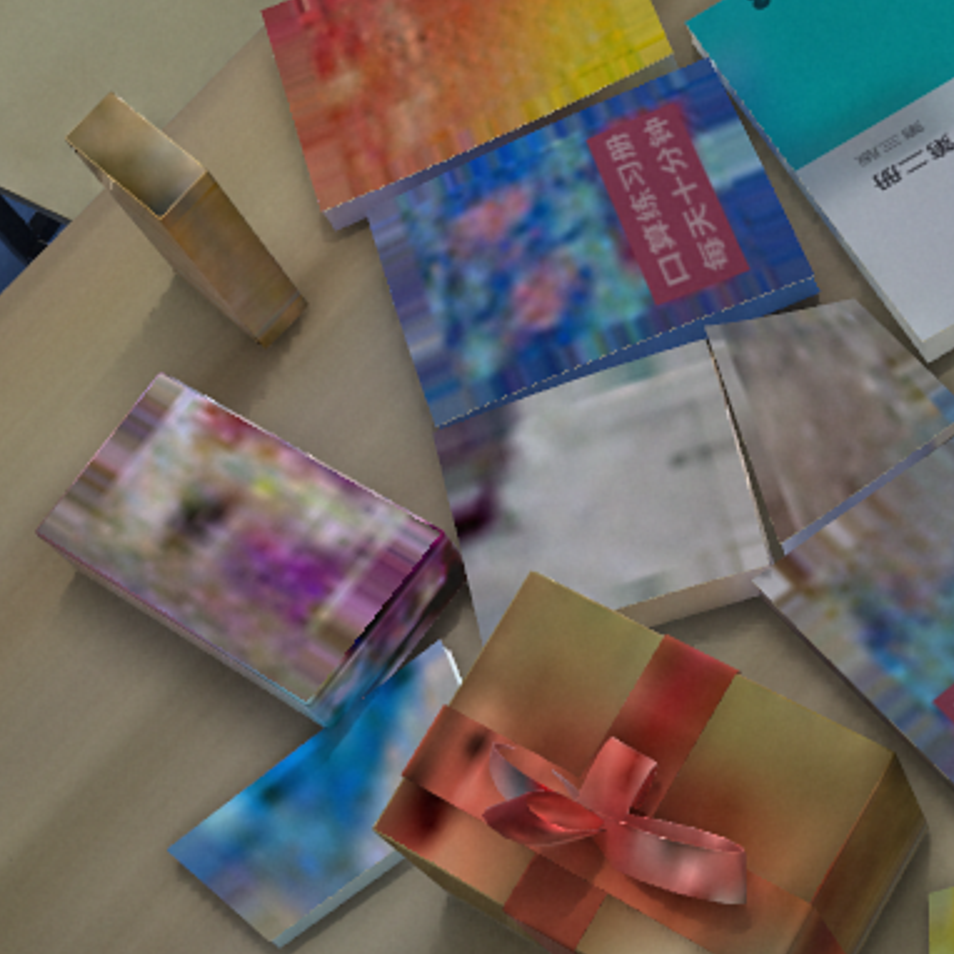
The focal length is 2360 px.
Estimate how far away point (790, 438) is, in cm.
121.9
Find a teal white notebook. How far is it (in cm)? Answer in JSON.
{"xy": [920, 78], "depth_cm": 128.7}
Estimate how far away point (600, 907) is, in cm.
104.5
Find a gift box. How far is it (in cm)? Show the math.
Pixel: (700, 902)
Edge pixels: (441, 709), (868, 934)
Size in the image = √((868 - 441)² + (934 - 709)²) = 483 px
Real size ≈ 22.3 cm
Distance from the camera = focal length × real size / size in the image = 2360 × 22.3 / 483 = 109.0 cm
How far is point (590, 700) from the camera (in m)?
1.09
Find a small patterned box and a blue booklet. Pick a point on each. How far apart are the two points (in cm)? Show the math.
Small patterned box: at (303, 548), depth ≈ 124.2 cm
Blue booklet: at (603, 280), depth ≈ 128.2 cm
Difference across the image ≈ 21.5 cm
Depth difference = 128.2 - 124.2 = 4.0 cm
Total distance = √(difference across the image² + depth difference²) = √(21.5² + 4.0²) = 21.9 cm
